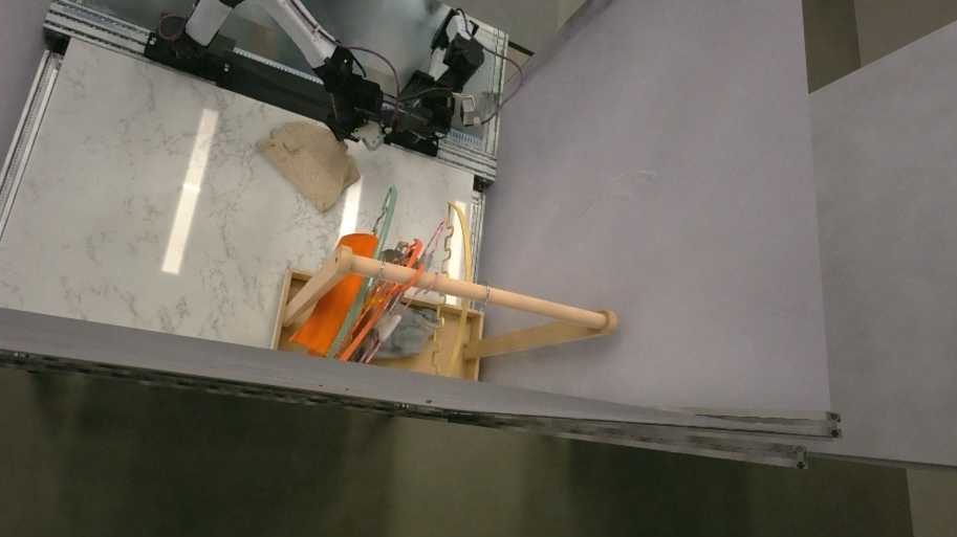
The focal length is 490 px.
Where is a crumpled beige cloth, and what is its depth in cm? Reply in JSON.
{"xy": [323, 156], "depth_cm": 133.9}
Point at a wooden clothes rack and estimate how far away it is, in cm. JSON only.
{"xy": [574, 321], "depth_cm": 90.3}
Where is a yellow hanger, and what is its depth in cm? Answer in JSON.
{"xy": [464, 225], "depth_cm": 94.5}
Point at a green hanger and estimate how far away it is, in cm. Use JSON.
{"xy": [393, 192], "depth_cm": 91.3}
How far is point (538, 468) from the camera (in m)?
2.353
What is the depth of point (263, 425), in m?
1.883
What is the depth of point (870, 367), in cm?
121.7
